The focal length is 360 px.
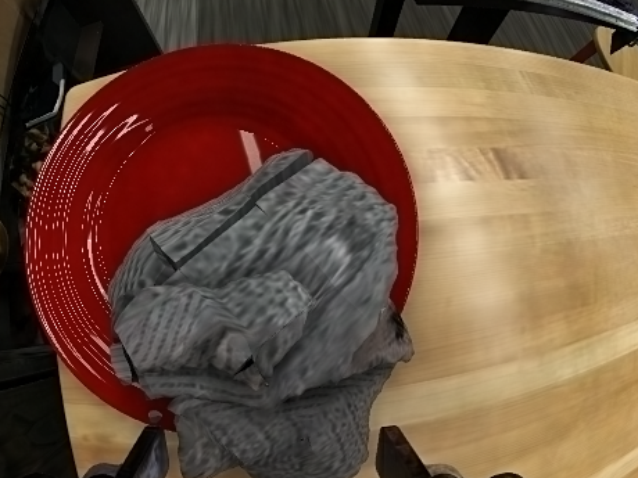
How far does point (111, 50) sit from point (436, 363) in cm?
157.0

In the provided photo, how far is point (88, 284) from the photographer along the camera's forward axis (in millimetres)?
197

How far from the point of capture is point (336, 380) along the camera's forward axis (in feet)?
0.436

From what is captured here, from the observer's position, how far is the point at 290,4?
4.837 feet

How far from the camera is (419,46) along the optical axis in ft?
0.865

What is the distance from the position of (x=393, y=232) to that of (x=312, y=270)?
36 mm

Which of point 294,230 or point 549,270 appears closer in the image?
point 294,230

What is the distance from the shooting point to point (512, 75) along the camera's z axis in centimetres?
26.8

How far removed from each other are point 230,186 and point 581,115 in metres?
0.329

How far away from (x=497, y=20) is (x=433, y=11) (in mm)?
1158

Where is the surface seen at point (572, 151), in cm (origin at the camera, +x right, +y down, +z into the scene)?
(22.8, -8.0, 25.8)

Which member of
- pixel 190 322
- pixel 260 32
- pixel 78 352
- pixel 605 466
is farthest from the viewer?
pixel 260 32

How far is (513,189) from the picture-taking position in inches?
9.62

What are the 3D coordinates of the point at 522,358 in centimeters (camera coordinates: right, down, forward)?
(15.0, 8.2, 22.1)

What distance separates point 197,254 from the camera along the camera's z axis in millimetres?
149

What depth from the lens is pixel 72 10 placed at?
0.873 meters

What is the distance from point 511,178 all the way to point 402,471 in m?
0.226

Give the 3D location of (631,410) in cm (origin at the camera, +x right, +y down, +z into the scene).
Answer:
(30.5, 15.0, 21.9)

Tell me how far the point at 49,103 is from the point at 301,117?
3.244 feet

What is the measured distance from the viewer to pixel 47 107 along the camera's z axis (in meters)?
0.768

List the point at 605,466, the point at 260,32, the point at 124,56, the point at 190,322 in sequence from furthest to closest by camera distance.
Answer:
the point at 260,32
the point at 124,56
the point at 605,466
the point at 190,322

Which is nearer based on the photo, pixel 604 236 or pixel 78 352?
pixel 78 352

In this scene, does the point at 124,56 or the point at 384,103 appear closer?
the point at 384,103
